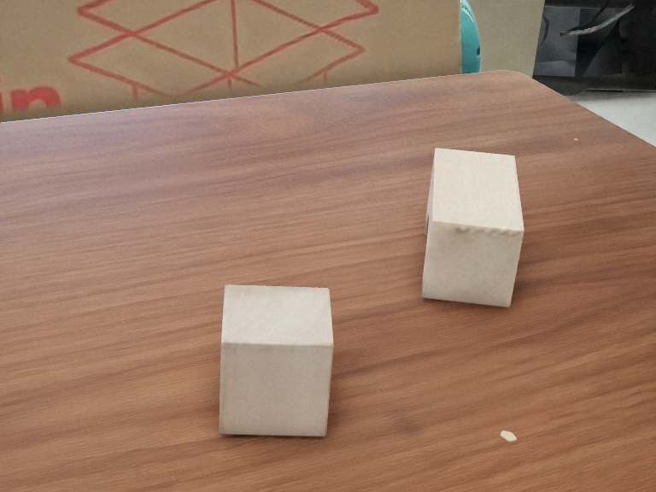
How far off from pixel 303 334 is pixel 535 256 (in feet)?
0.450

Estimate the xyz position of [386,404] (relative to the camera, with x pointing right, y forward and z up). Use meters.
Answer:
(0.016, 0.290, -0.044)

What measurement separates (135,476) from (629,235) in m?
0.220

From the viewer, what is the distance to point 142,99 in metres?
0.495

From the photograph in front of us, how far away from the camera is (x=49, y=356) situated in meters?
0.300

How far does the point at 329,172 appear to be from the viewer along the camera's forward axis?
0.427 metres

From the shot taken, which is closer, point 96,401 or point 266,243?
point 96,401

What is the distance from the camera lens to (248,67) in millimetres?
514

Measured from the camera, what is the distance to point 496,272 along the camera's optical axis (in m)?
0.333

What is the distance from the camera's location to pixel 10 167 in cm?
41.1

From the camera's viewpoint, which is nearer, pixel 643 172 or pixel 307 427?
pixel 307 427

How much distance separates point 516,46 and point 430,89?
1.591m

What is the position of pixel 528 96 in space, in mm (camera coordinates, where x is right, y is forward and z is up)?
(101, 523, 76)

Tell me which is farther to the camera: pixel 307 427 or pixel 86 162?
pixel 86 162

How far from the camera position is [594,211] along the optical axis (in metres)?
0.409

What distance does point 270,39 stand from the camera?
0.516 meters

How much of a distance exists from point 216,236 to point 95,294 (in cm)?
5.6
